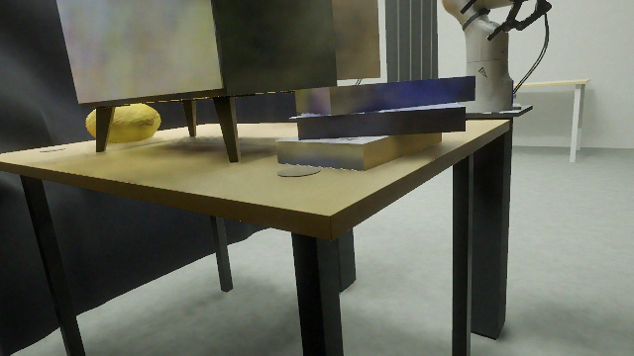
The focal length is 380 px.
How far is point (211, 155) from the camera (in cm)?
75.0
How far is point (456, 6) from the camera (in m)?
1.064
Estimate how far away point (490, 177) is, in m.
1.139
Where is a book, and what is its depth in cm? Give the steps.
Position in the image: (311, 124)
Opposite edges: (297, 126), (465, 117)
Apparent size = √((465 - 297)² + (126 - 117)²) = 168 px
True size ≈ 24.1 cm
Distance = focal length × true size / apparent size = 380 × 24.1 / 168 = 54.5 cm
